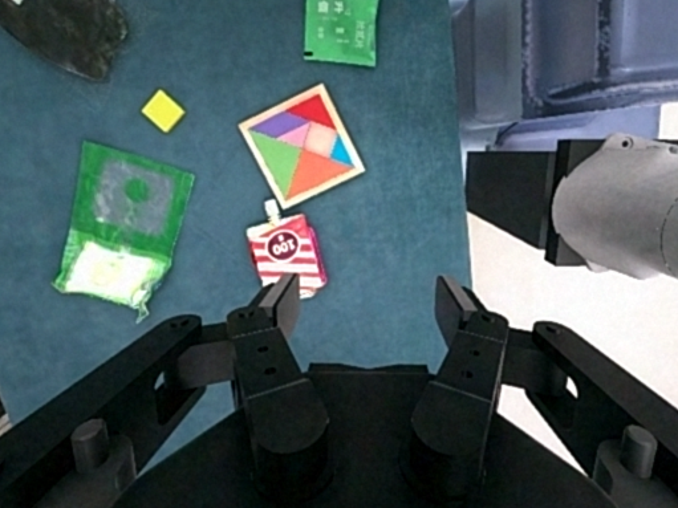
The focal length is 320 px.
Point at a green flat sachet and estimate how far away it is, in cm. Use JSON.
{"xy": [336, 36], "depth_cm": 38.4}
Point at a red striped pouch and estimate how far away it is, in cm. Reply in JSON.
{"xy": [284, 247], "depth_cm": 41.2}
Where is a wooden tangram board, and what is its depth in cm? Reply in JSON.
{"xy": [323, 138], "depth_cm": 41.2}
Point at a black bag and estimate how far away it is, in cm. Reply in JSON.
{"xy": [40, 19], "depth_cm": 34.7}
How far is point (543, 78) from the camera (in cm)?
51.7
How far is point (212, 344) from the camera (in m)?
0.098
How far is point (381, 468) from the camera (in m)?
0.055
